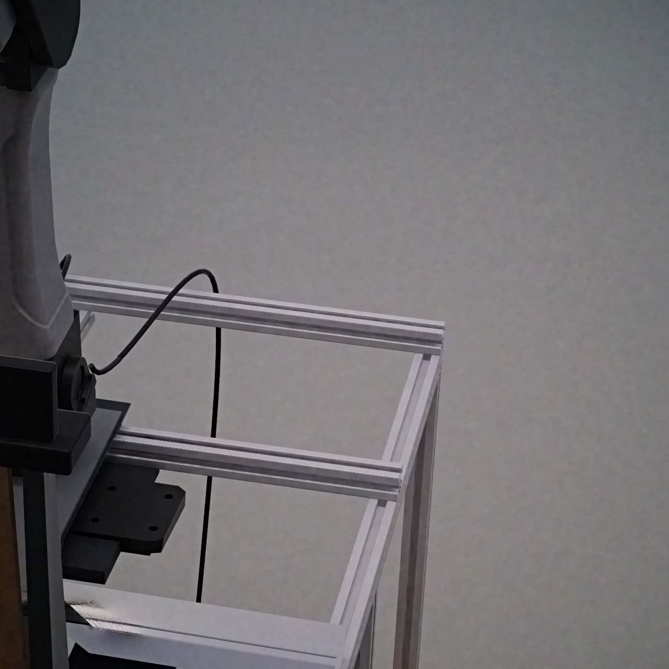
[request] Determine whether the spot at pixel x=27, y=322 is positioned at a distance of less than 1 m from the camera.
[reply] no
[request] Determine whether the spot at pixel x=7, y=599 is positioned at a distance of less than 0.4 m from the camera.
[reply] no
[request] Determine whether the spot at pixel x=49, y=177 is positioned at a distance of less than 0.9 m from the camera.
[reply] no
